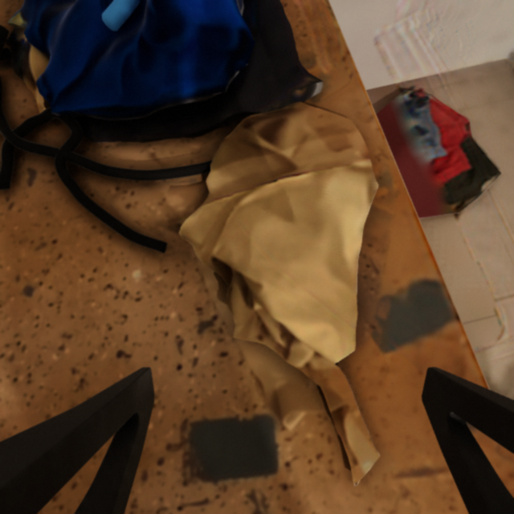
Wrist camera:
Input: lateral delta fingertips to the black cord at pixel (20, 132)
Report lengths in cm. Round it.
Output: 16 centimetres to the left.
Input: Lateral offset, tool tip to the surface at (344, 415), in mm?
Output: 37 millimetres to the right.
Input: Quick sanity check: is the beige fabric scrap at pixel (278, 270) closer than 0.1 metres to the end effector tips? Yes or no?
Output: Yes.
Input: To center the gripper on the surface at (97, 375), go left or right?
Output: Left.
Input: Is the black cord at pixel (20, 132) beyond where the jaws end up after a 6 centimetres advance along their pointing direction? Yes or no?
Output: Yes.
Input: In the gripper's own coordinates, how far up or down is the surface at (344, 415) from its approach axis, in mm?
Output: 63 millimetres down.
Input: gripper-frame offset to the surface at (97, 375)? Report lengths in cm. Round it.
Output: 10 centimetres to the left, 5 centimetres down, 6 centimetres forward.
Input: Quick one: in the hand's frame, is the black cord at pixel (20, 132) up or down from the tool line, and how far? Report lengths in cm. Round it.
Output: 8 centimetres up.
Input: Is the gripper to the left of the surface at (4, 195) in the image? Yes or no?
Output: No.
